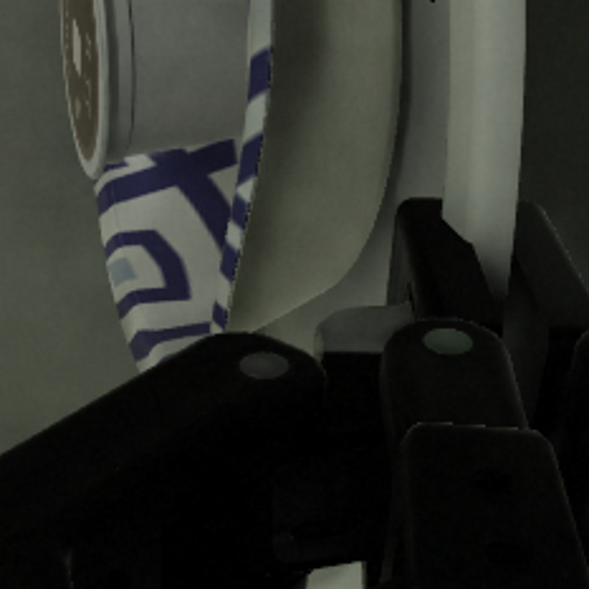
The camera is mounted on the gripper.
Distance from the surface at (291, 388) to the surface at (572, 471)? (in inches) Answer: roughly 1.3in
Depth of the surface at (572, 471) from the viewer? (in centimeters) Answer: It's 13.0cm away.
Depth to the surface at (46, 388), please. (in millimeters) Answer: Looks like 441mm.
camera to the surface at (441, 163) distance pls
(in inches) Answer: About 8.3in.
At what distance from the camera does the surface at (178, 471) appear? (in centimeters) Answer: That's 10.6cm.
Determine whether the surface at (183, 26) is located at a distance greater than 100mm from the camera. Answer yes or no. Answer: Yes.
